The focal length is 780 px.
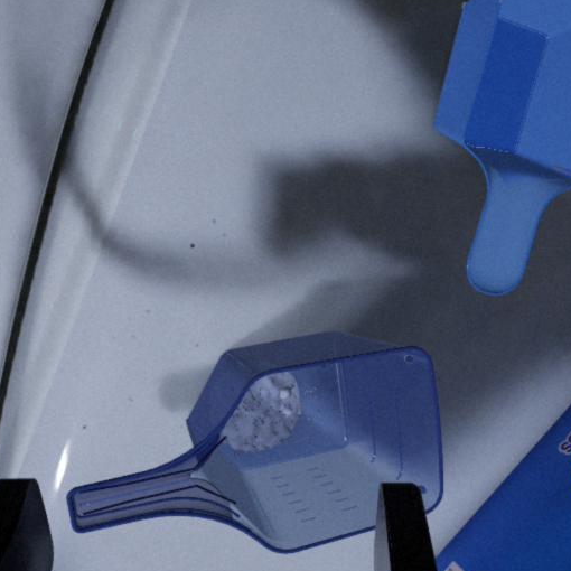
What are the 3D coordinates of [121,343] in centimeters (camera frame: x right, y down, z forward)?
(-6.5, 2.3, 30.8)

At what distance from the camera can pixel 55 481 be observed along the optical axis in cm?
31.0

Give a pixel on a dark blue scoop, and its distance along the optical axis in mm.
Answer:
(338, 439), 337 mm

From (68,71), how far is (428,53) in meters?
0.14

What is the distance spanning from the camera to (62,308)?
0.31 m

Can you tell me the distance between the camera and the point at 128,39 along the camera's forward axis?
316 mm

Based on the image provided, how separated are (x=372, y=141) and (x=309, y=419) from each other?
0.12 m

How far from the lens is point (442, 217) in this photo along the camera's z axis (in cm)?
33.6

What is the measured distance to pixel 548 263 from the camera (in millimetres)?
353

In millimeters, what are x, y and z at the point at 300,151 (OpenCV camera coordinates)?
(6, -54, 315)

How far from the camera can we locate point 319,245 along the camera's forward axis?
0.32 metres

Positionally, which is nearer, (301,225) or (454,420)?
(301,225)

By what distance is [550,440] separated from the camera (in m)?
0.36

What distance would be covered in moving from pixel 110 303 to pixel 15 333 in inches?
1.86

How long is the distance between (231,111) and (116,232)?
0.213 feet

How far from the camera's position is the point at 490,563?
330 mm

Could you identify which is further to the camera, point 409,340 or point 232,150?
point 409,340
